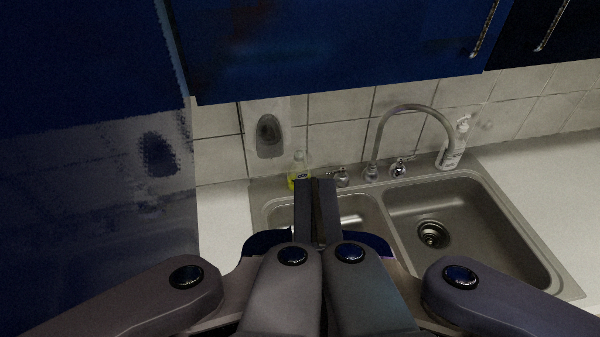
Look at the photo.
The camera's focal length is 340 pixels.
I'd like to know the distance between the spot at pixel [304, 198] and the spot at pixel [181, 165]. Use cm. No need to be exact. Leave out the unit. 25
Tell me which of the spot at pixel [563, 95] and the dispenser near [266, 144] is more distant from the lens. spot at pixel [563, 95]
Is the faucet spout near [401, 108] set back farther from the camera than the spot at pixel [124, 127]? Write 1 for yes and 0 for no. 1
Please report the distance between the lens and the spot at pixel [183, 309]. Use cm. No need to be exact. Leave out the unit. 5
